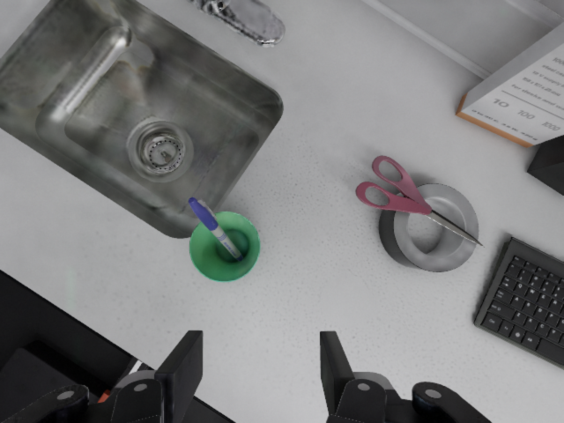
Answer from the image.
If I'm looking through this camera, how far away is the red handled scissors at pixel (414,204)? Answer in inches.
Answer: Somewhere near 14.6 in.
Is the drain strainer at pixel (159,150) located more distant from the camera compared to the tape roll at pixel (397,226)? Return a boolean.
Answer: true
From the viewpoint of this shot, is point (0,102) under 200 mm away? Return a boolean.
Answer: false
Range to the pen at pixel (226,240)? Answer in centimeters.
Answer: Close to 34.9 cm.
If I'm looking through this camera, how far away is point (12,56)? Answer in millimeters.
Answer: I'd estimate 424 mm.
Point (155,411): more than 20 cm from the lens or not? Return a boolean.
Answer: false
